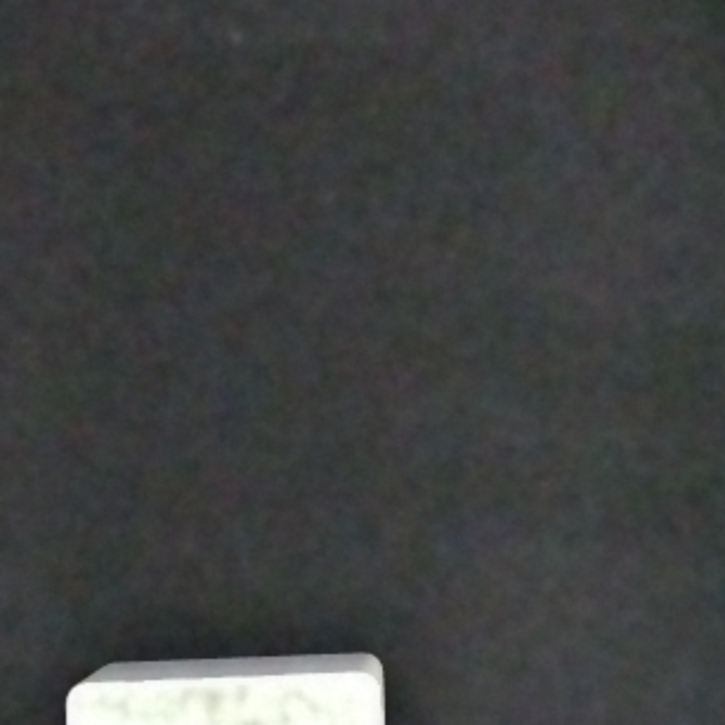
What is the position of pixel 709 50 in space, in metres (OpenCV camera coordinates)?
(0.044, -0.039, 0.217)

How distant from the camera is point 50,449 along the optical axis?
21.7 centimetres

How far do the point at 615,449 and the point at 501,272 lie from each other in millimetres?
27

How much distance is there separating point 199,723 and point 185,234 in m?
0.062

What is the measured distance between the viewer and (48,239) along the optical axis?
0.218 m

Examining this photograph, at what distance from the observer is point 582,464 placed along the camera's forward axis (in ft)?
0.705

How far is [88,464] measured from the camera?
0.216m

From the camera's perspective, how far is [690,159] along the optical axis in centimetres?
21.6

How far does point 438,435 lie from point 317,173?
0.120ft

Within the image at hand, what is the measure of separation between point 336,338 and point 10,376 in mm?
42

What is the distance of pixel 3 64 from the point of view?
0.719 feet

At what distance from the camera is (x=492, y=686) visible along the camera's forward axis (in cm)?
21.4

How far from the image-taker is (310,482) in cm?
21.6

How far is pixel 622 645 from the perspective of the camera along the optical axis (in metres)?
0.214

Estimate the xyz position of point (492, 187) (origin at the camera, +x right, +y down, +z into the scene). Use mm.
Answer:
(16, -22, 217)

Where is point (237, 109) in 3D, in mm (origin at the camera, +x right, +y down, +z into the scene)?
(-16, -32, 218)
